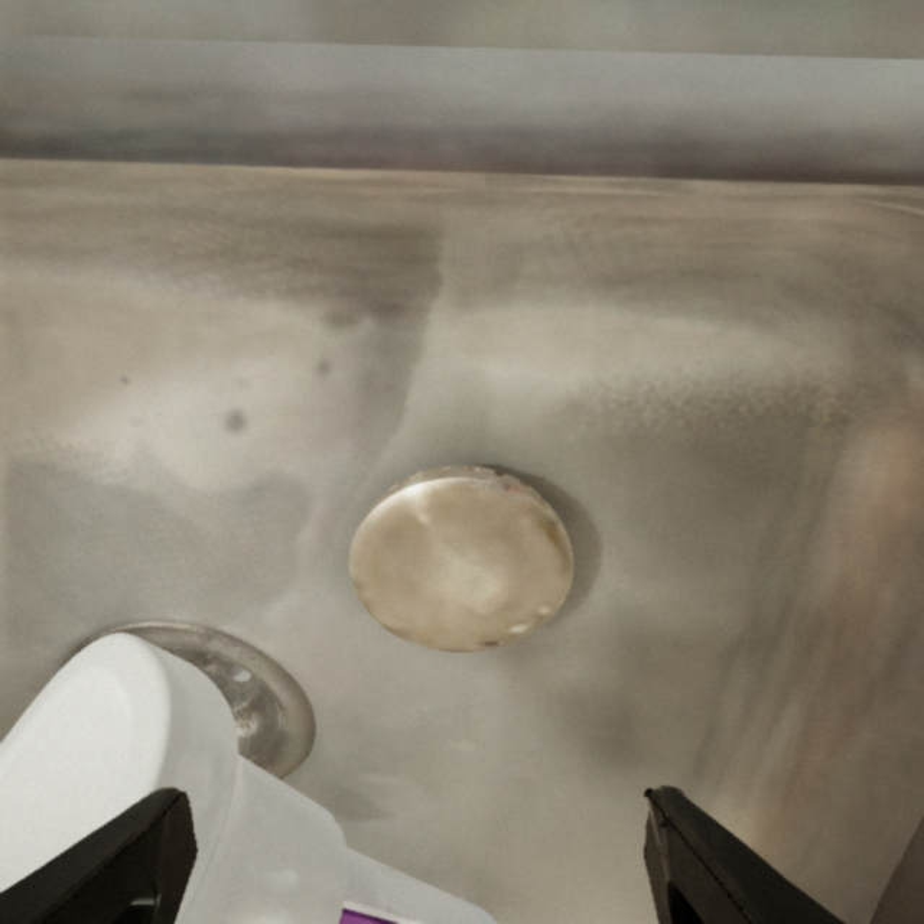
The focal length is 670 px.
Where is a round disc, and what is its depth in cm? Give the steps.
Pixel: (452, 589)
Endpoints: (349, 558), (573, 558)
Apparent size = 573 - 349 = 224 px
Actual size ~ 5.7 cm
Distance = focal length * actual size / apparent size = 670 * 5.7 / 224 = 17.0 cm
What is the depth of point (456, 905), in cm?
25.5
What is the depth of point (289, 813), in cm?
20.1
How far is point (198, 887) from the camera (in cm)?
14.9
